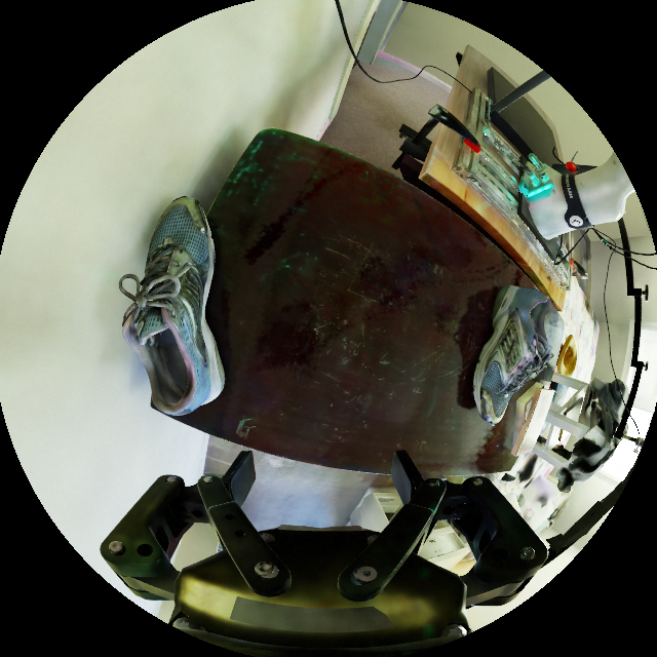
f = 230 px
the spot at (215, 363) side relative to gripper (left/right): Left.
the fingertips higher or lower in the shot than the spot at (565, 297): Lower.
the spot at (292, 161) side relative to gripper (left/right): Left.
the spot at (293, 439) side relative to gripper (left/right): Left.
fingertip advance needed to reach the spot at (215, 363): 119 mm.
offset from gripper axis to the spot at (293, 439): Left: 50 mm; down: 83 mm.
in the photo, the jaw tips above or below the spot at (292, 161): Below.
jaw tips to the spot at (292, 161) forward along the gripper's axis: 136 mm.
